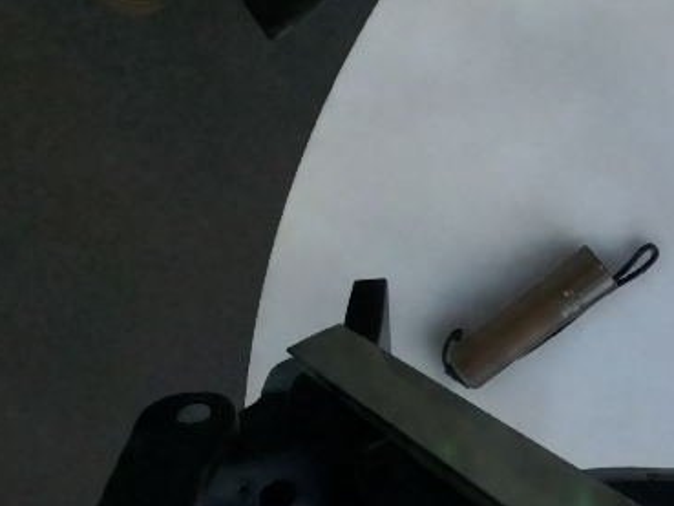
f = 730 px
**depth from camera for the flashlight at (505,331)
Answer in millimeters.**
Approx. 360 millimetres.

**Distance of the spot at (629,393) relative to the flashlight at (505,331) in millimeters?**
Approx. 89 millimetres.

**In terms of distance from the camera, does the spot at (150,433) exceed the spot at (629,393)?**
No.

